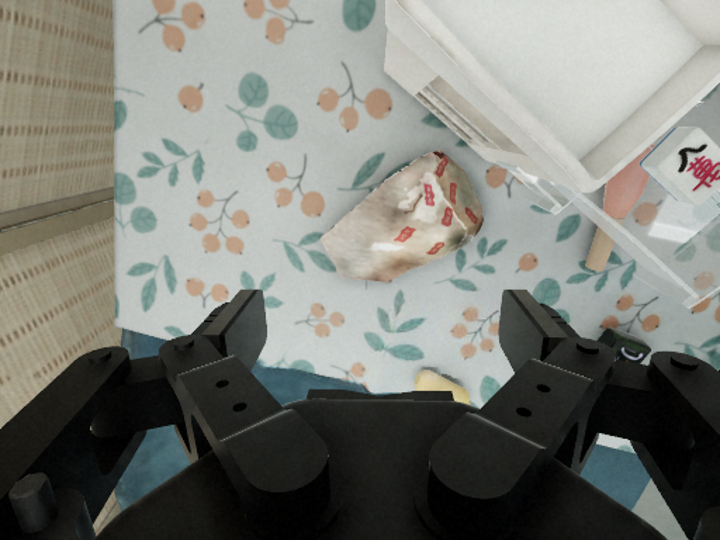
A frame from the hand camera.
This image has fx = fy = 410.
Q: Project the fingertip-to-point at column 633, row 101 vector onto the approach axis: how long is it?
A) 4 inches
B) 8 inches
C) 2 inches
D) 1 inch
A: A
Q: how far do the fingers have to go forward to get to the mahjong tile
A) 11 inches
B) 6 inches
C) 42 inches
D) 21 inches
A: B
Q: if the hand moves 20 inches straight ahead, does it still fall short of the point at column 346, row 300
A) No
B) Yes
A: A
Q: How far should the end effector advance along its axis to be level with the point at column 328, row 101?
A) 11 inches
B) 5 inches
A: A
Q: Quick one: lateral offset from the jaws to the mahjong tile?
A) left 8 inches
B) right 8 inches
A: B
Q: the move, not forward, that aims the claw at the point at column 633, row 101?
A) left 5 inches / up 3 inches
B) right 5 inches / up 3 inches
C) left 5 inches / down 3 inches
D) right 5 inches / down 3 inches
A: B
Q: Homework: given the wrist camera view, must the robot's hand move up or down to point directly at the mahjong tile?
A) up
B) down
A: A
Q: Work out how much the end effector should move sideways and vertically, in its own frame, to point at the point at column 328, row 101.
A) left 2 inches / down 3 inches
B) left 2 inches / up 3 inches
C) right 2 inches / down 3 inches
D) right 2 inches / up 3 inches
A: B
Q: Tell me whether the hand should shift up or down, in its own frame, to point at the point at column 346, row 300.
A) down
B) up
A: A
